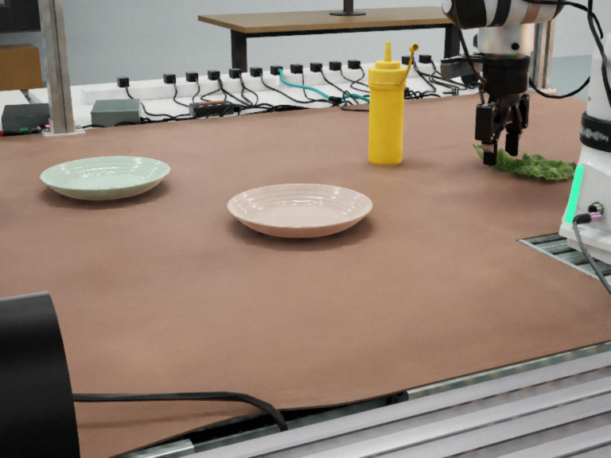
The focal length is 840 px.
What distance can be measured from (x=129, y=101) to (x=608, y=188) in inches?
47.19

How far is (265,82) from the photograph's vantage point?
220.5cm

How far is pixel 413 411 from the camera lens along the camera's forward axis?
457 mm

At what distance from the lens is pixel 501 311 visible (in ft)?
2.864

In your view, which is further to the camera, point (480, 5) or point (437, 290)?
point (480, 5)

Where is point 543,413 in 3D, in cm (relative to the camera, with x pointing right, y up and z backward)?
(12.9, -10.0, -45.4)

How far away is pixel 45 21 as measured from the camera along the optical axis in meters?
1.602

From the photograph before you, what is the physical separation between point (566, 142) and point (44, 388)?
154.0 cm

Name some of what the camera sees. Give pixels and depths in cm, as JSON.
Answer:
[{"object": "light green plate", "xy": [79, 174], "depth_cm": 136.0}, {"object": "desk cables", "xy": [234, 75], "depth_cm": 219.4}, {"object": "yellow sauce bottle", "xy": [386, 101], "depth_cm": 140.5}, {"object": "green lettuce leaf", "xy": [507, 165], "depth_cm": 140.3}, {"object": "beige plate", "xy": [301, 211], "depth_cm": 118.8}]

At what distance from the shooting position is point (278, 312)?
87.4 cm

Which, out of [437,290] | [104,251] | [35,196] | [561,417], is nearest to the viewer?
[561,417]

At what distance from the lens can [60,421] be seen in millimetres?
176

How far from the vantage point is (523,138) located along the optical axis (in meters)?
1.633

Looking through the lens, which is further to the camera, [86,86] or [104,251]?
[86,86]

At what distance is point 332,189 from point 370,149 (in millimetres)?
258

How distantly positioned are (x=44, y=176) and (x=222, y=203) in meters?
0.287

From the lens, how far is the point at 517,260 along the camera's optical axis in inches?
39.84

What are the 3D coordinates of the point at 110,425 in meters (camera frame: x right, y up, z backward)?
(-0.155, -0.157, -0.669)
